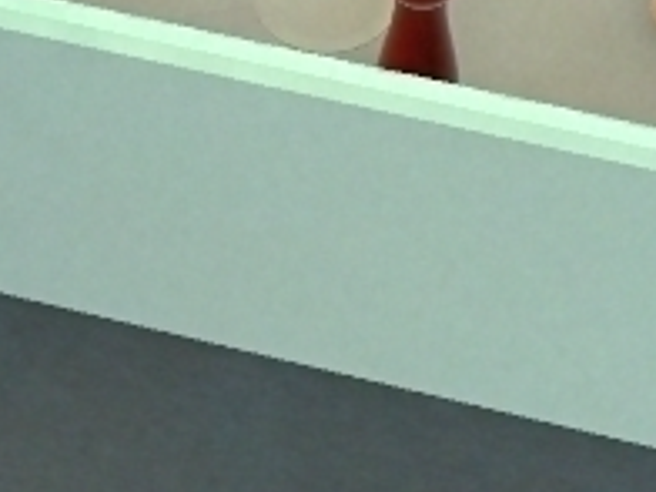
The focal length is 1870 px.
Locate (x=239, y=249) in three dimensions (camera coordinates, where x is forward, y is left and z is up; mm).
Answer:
(357, 17, -1)

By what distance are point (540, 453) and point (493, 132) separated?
0.169 m

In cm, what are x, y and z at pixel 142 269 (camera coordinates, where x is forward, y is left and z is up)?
(37.5, 3.7, -0.5)

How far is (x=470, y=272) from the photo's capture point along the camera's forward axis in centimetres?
34.1

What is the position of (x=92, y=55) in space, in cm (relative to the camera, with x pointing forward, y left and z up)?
(31.1, 3.9, 3.2)

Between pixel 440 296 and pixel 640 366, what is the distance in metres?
0.041

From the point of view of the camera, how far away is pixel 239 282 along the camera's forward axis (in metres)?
0.369

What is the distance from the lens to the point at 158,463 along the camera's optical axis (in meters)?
0.525

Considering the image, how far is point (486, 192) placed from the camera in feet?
1.036

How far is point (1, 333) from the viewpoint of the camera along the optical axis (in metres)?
0.476

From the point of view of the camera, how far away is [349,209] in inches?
13.10

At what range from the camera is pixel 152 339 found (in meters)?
0.455

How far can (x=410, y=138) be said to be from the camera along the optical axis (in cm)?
30.8

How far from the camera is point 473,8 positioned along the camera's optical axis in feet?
1.389

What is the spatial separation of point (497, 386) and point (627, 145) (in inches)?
3.71
